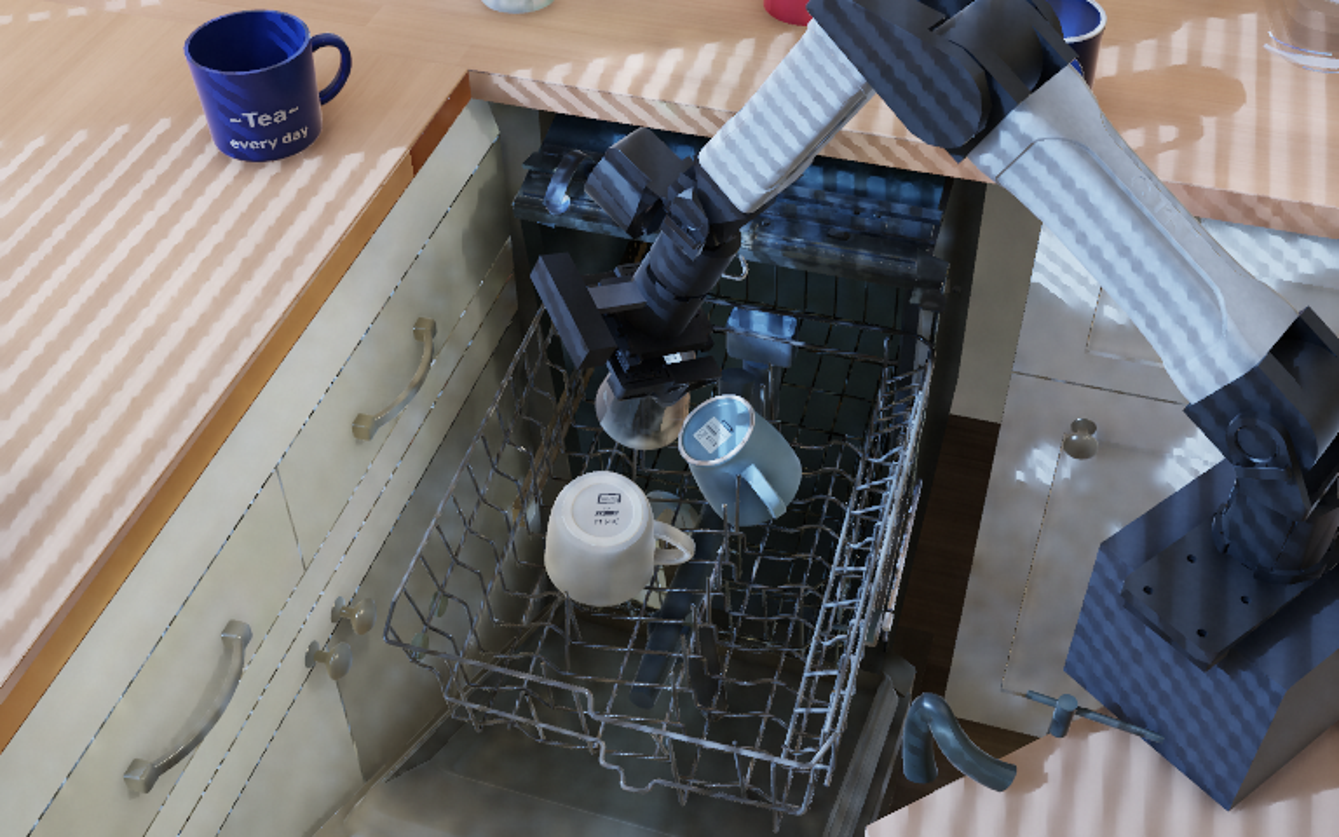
I'm about to grab the dark blue mug at column 253, row 88. How wide is it in meters? Answer: 0.13
How distant is the dishwasher rack at column 747, row 332 from the light blue mug at column 726, row 452 in meters? Answer: 0.14
From this vantage point, how far off is the light blue mug at column 726, row 452 in meters? Answer: 1.29
